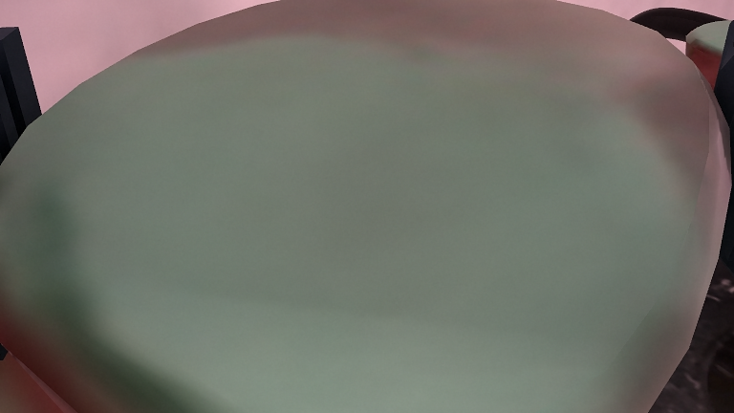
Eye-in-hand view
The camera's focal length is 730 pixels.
The distance between the lens and the point at column 441, row 135 is 6.2 centimetres.
From the lens, the point at column 279, row 109 is about 6.7 centimetres away.
From the camera's viewpoint, the closer of the point at column 278, row 119 and the point at column 565, row 349 is the point at column 565, row 349.
The point at column 384, row 62 appears at a camera distance of 7.4 centimetres.
